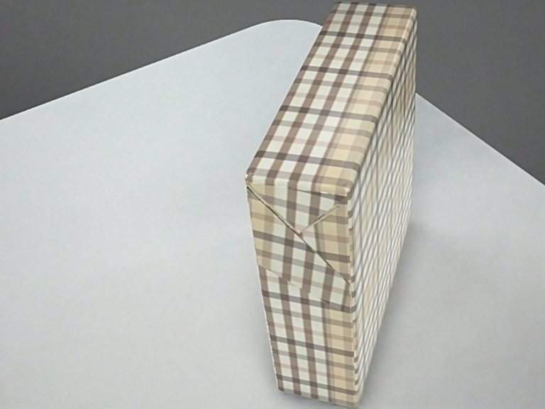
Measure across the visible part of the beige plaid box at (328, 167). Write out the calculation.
Physical size ≈ 13.8 cm
Opposite edges: (318, 399), (336, 2)
Size in pixels = √((336 - 318)² + (399 - 2)²) = 397 px
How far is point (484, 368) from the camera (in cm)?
27.4
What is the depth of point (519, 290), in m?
0.298
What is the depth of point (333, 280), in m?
0.222
